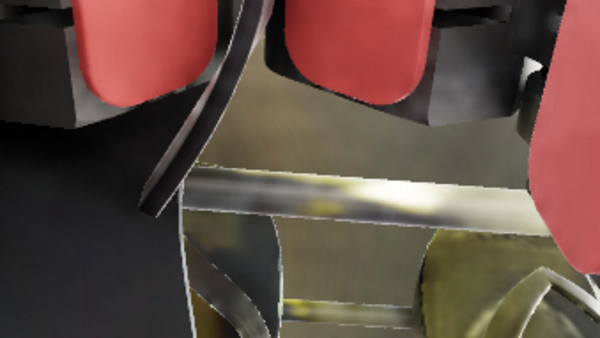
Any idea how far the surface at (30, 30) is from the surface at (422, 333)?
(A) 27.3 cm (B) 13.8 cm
(A)

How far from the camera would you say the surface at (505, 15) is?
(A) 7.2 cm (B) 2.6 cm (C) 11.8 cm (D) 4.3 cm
(C)

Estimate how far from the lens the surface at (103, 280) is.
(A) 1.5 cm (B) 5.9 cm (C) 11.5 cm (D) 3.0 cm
(C)

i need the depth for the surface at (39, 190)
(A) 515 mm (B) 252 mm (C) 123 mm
(C)

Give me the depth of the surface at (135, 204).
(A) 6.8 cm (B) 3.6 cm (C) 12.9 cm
(C)

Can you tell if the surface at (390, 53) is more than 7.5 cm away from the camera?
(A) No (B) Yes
(B)

